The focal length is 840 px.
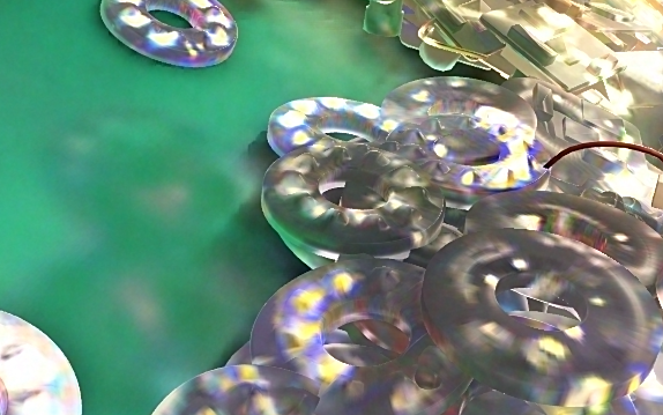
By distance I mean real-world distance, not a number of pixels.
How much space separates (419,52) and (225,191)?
112 mm

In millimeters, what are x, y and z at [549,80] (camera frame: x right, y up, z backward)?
(67, 39, -259)

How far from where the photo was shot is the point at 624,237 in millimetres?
174

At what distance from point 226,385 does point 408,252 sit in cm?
5.7

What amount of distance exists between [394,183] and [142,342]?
0.214 ft

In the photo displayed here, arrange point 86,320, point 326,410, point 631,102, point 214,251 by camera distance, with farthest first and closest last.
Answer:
1. point 631,102
2. point 214,251
3. point 86,320
4. point 326,410

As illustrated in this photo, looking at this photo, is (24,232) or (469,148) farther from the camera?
(469,148)

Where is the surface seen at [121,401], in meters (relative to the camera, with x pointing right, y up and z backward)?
(-0.038, -0.035, -0.155)

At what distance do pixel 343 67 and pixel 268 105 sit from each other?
4.3cm

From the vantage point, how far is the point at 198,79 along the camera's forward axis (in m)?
0.237

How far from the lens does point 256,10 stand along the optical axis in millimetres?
279

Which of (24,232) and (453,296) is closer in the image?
(453,296)

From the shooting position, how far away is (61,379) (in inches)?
5.76

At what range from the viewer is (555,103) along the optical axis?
243mm

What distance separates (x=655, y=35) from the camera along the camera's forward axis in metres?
0.309

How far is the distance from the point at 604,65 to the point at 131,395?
17.4 centimetres

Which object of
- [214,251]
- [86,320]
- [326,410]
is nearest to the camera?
[326,410]

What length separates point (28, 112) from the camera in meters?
0.199

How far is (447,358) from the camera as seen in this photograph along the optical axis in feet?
0.461

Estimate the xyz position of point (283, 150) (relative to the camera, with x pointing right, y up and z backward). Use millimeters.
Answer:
(-12, 14, -204)

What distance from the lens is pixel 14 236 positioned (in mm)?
172
